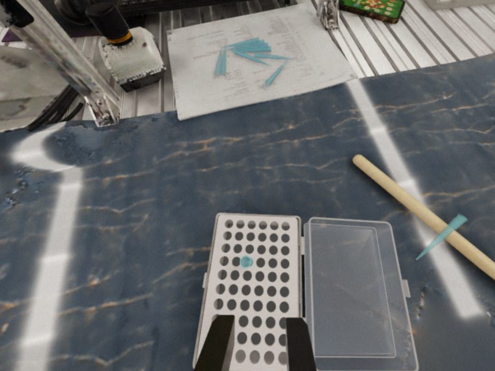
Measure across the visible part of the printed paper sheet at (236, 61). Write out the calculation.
Physical size ≈ 29.7 cm
Edge pixels: (171, 76), (332, 40)
Apparent size = sqrt((332 - 171)^2 + (76 - 40)^2) = 165 px
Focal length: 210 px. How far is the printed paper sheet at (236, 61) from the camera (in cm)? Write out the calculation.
Distance = focal length * physical size / apparent size = 210 * 29.7 / 165 = 37.8 cm
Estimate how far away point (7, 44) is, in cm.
39.8
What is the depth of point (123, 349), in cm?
20.2
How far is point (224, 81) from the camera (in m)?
0.352
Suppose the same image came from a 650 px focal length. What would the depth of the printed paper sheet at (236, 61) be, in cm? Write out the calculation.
Distance = focal length * physical size / apparent size = 650 * 29.7 / 165 = 117.0 cm
